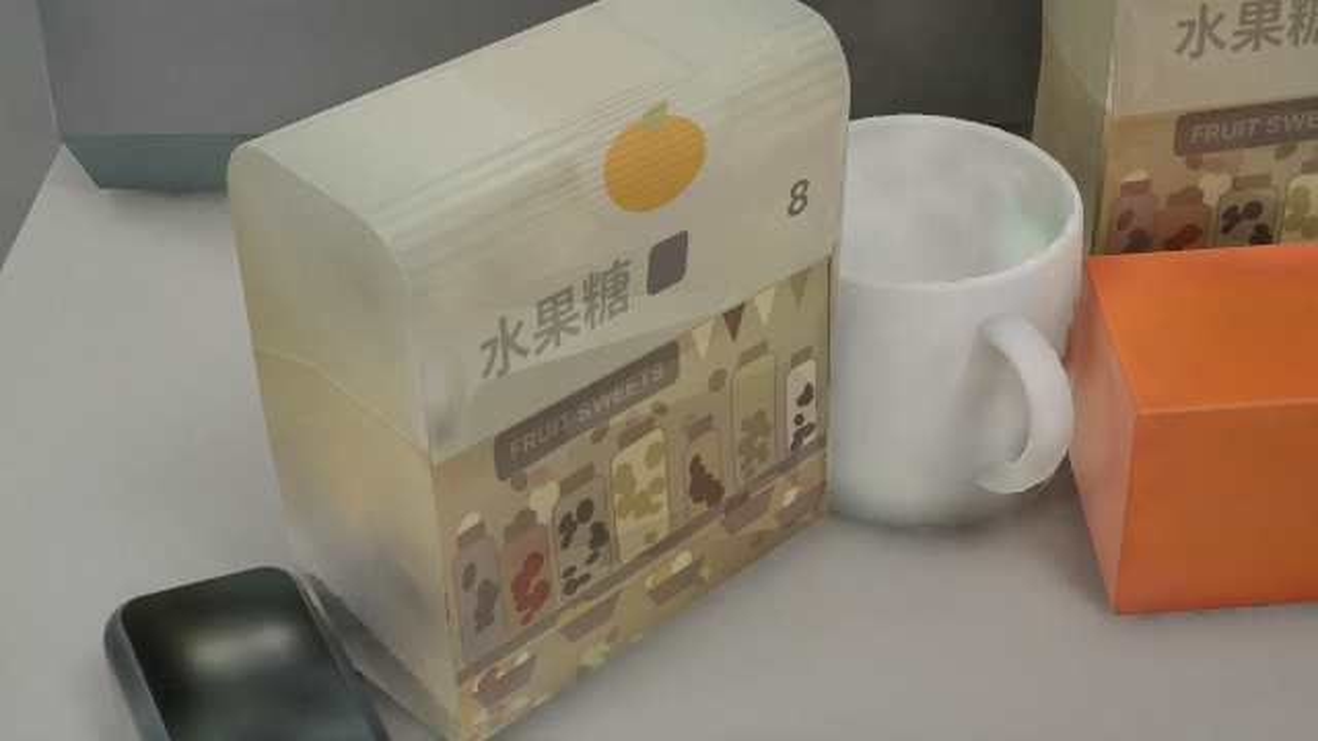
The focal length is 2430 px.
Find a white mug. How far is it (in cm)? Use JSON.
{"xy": [987, 355], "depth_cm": 45.7}
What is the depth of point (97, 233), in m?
0.59
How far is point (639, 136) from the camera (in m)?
0.40
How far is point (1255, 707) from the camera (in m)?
0.44
